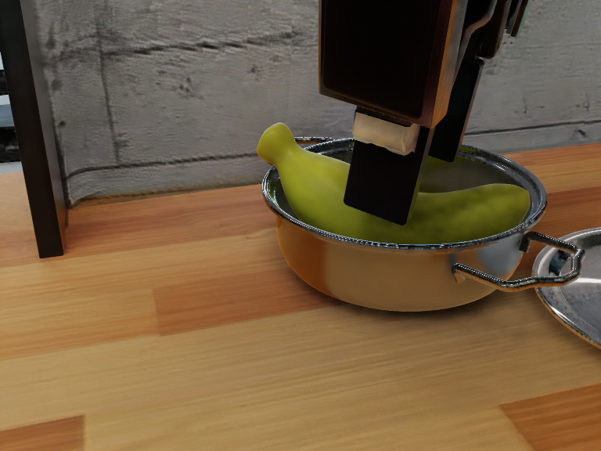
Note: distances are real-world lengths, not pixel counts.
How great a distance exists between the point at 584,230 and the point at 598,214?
0.091 ft

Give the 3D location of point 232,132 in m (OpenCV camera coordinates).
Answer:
(-0.031, -0.042, 0.315)

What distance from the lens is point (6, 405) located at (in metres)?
0.19

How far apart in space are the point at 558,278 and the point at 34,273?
0.18 meters

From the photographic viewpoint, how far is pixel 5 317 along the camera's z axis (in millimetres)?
229

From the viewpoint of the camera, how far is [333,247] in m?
0.22

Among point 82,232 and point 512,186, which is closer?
point 512,186

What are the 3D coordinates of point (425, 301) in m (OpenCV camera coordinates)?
(0.039, 0.024, 0.217)

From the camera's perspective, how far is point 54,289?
9.62 inches

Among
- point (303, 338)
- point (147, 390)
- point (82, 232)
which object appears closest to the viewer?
point (147, 390)

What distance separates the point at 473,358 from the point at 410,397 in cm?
2.7

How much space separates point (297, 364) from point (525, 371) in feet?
0.22

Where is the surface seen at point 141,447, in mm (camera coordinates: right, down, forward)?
(-40, 56, 176)

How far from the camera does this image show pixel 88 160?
11.84 inches

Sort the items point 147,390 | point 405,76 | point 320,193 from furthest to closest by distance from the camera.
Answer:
point 320,193
point 147,390
point 405,76

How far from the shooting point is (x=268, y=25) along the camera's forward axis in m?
0.30

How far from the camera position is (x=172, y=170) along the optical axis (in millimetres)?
313

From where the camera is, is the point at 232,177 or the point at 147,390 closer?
the point at 147,390

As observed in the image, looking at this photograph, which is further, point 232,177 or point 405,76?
point 232,177

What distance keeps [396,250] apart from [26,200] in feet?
0.61

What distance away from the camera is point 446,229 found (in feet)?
0.74

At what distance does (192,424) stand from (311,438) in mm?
32

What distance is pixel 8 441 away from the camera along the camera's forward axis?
178mm
